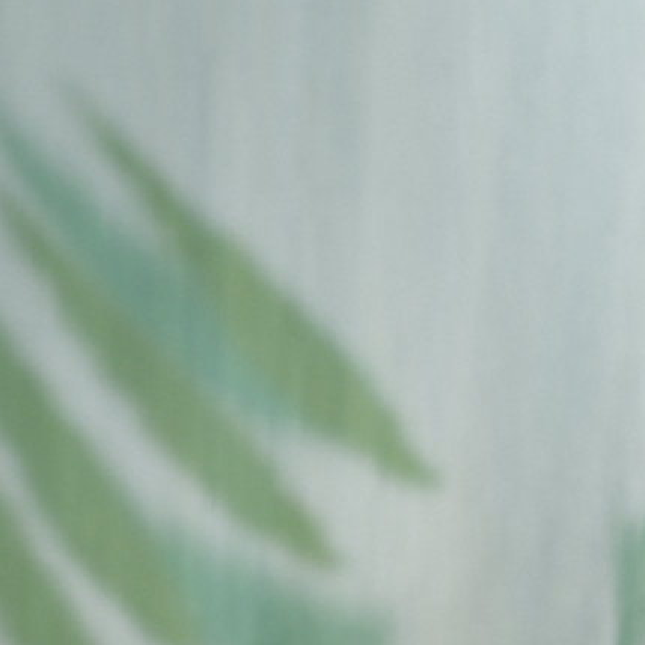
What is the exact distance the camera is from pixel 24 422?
0.303 ft

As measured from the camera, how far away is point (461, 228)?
94mm

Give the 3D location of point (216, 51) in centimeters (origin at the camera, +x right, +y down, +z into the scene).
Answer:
(-0.5, -1.3, 9.0)

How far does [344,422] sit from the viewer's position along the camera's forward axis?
9.2 cm

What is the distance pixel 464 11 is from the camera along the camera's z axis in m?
0.093

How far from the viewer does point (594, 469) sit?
10.1 centimetres

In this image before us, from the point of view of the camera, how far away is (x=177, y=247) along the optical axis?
0.298 feet

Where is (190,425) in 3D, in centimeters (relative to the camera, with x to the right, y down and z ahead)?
(-0.7, 0.5, 9.1)

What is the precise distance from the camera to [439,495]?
0.094 metres

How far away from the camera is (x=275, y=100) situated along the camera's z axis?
3.57 inches

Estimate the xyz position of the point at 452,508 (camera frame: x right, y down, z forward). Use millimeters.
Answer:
(7, 10, 95)

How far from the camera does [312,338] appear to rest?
0.091 m
